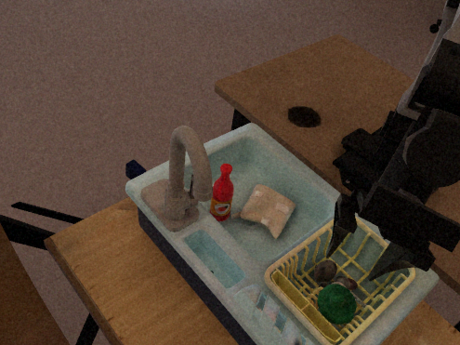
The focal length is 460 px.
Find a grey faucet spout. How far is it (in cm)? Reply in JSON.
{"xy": [174, 200], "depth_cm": 59.7}
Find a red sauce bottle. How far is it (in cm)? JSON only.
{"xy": [223, 196], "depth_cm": 67.5}
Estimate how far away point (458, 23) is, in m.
0.511
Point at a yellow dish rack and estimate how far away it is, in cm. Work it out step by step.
Location: (284, 289)
Opposite edges: (303, 241), (377, 316)
Apparent size = sqrt((377 - 303)^2 + (316 - 241)^2) = 105 px
Actual size ≈ 13.1 cm
Depth = focal length * actual size / apparent size = 460 * 13.1 / 105 = 57.4 cm
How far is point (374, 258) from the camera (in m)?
0.673
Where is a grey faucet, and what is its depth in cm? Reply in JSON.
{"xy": [153, 203], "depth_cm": 64.2}
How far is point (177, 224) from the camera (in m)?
0.621
